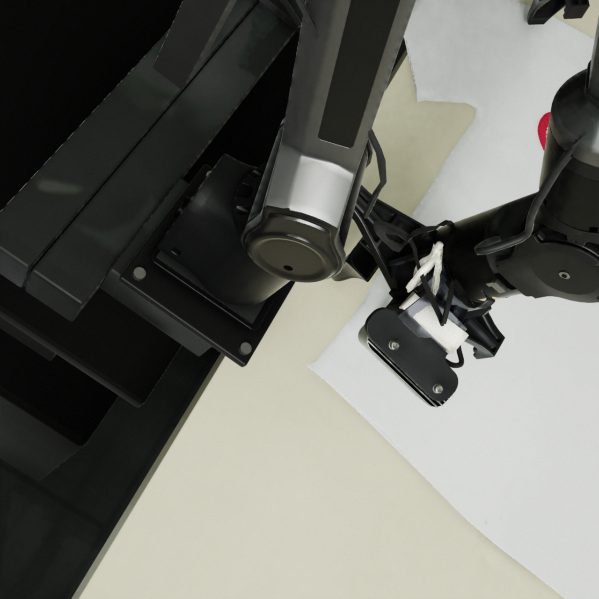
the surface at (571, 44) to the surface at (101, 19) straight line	61.6 cm
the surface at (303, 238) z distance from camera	40.7 cm
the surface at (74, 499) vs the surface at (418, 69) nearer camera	the surface at (418, 69)
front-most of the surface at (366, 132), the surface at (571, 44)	the surface at (366, 132)
